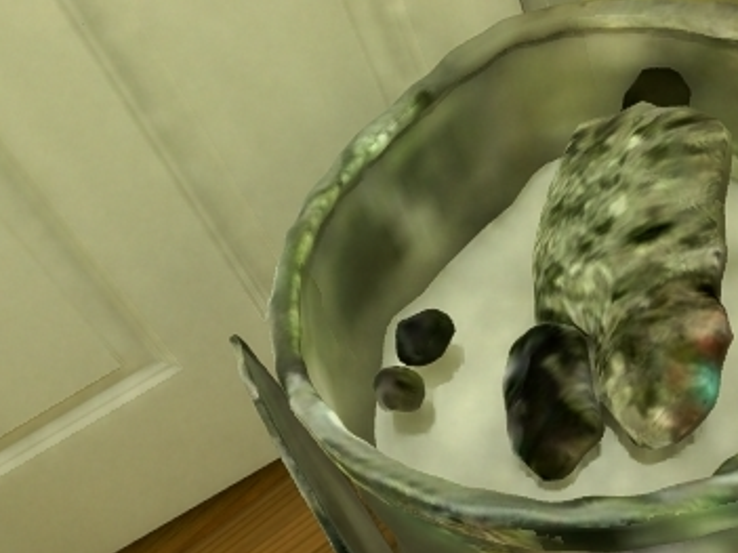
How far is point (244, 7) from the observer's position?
0.93m

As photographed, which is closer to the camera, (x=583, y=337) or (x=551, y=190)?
(x=583, y=337)

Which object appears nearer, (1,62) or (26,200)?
(1,62)

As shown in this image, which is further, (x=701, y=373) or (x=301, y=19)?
(x=301, y=19)

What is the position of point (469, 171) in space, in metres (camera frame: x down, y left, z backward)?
(-0.091, -0.086, -1.004)

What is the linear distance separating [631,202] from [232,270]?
43.1 centimetres

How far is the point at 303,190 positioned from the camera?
3.534 ft

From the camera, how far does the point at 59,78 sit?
90.1cm

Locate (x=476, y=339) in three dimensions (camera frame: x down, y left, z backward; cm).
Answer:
(5.1, -8.5, -92.6)

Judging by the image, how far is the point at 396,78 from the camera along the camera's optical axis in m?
1.05

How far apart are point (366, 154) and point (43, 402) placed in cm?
44.2

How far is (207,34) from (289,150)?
0.15 m

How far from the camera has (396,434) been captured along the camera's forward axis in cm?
91.4

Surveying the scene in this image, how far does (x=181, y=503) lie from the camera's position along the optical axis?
1291mm

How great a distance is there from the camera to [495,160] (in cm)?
101.6

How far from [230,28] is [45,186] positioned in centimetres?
20.6

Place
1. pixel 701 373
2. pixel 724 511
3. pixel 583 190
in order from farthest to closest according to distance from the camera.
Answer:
1. pixel 583 190
2. pixel 701 373
3. pixel 724 511

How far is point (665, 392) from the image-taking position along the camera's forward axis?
723 millimetres

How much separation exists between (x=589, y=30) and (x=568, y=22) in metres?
0.03

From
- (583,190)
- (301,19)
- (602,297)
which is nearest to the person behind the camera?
(602,297)

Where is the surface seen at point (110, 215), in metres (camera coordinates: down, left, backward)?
(-0.055, 0.230, -1.003)

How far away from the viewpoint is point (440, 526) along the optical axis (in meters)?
0.73

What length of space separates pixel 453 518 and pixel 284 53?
0.46 meters
